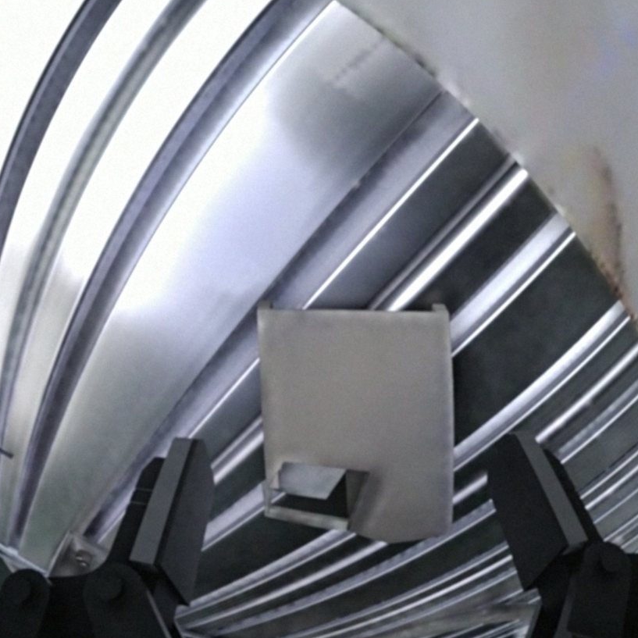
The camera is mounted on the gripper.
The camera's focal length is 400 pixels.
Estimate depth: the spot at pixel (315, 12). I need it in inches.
2.9
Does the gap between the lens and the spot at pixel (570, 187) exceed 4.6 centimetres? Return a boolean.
True
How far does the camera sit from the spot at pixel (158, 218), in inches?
3.8
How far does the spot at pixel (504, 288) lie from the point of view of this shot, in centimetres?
10.4
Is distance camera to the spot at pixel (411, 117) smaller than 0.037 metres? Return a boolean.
False
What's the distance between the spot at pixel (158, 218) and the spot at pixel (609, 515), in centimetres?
25.0
